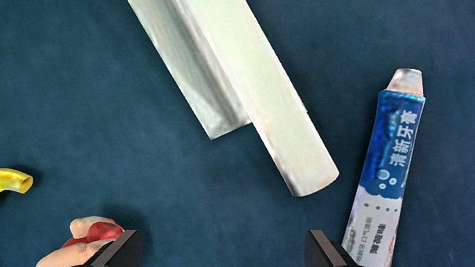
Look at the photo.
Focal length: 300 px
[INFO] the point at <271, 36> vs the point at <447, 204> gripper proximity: the point at <271, 36>
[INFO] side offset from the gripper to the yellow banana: 18.3 cm left
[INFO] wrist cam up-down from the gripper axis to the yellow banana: 1.2 cm up
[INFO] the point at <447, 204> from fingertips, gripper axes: 19.7 cm right; 1.4 cm down; 12.4 cm forward
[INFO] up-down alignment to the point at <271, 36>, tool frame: 13.5 cm up
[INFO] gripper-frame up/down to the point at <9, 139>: 4.4 cm up
